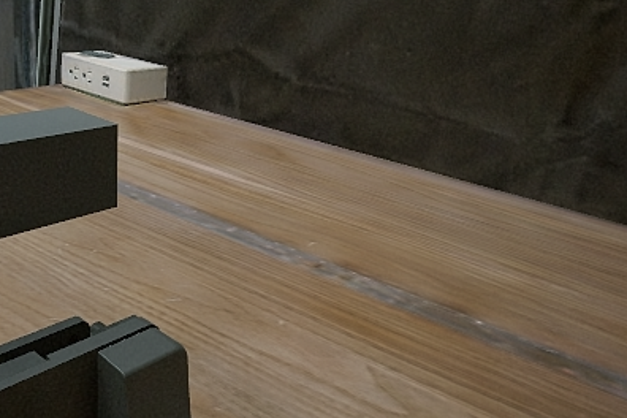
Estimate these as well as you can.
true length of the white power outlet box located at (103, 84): 15.3 cm
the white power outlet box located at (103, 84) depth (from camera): 88.0 cm
